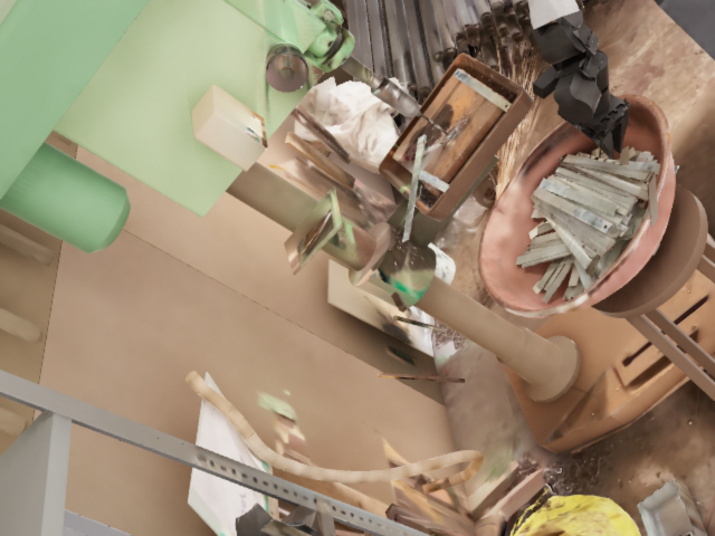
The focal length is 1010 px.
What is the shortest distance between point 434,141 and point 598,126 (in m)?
0.596

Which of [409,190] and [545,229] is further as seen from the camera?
[409,190]

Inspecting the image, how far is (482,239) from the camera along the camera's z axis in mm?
1994

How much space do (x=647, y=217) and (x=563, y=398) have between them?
1086 mm

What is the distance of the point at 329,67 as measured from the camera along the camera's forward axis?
2.001 m

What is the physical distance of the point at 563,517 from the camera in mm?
2351

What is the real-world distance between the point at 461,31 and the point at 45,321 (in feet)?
6.679

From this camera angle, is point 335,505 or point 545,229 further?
point 545,229

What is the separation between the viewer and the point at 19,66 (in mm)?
1818

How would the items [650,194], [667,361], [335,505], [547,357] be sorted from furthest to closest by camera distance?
[547,357], [667,361], [335,505], [650,194]

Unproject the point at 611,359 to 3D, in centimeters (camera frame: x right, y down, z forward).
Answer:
(64.8, 23.2, 257.1)

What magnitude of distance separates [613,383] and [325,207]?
0.902m

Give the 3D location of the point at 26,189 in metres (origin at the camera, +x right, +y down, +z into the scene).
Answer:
(-0.659, -0.157, 2.008)

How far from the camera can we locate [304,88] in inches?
79.45

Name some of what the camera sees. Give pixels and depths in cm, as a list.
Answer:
- beige hose (215, 399): 206.2 cm
- silver metal strip (577, 212): 183.9 cm
- drill press work tray (460, 150): 216.0 cm
- grey slotted rack (26, 467): 140.5 cm

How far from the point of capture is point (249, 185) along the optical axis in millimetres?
2164

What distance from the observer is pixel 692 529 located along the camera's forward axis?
7.297 feet

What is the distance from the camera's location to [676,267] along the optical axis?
5.669 feet
